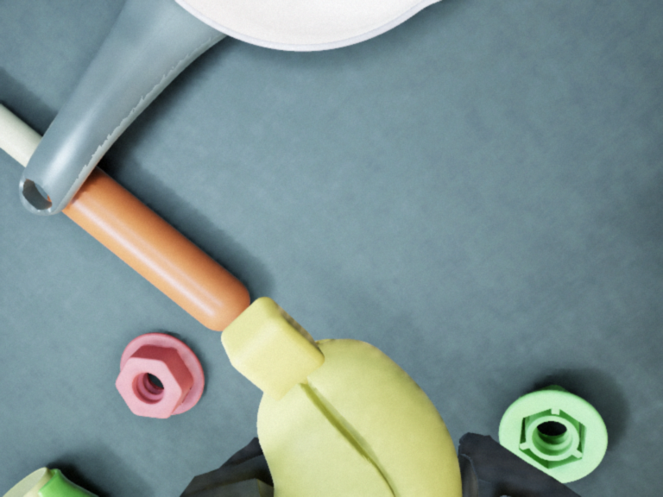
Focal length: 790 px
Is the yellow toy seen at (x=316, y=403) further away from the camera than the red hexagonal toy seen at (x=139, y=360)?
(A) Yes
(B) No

B

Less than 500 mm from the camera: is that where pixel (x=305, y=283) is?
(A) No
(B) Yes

B

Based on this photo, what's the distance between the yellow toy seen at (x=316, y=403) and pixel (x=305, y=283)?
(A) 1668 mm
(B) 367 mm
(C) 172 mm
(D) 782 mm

C

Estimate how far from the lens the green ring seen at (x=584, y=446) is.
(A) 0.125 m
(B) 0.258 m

B

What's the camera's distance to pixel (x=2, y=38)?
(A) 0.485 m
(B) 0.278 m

B

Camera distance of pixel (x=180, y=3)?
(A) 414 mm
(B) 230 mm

B

